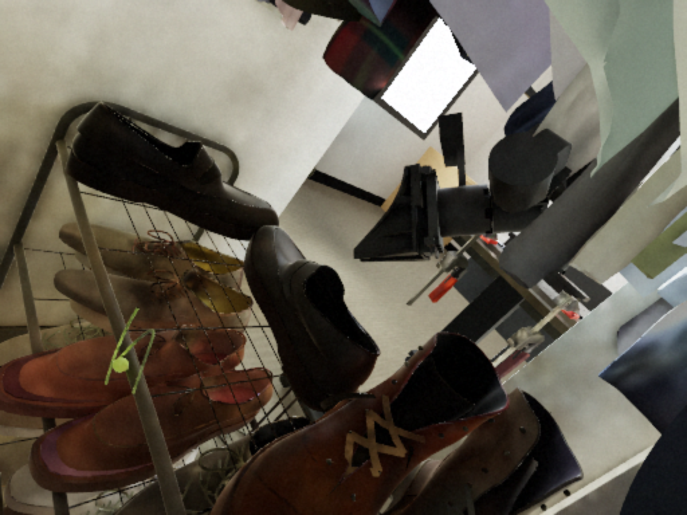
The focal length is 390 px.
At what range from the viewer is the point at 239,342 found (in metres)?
0.67

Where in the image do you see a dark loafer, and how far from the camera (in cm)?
(329, 335), 44.1 cm

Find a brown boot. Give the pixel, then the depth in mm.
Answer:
(443, 409), 349 mm

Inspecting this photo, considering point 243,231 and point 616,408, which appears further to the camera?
point 243,231

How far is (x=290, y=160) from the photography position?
82.6cm

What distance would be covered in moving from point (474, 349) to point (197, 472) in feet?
1.13

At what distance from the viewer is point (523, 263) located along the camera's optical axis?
0.39 metres

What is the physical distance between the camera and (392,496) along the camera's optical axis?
1.342 ft

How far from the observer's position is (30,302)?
1.828 feet

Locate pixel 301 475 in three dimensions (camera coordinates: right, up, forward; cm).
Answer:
(-3.0, -15.7, 27.9)

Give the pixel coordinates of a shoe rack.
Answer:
[164,479]

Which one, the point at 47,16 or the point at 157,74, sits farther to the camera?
the point at 157,74

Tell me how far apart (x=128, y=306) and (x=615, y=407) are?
66.6 centimetres

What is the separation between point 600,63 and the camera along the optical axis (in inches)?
5.17

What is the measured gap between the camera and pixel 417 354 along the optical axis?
14.12 inches

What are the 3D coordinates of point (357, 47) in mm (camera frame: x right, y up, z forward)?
(15, 229, 425)

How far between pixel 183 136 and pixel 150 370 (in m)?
0.37

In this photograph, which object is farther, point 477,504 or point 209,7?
point 209,7

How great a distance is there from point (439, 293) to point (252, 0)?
666mm

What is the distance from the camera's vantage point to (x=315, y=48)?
68.1 centimetres
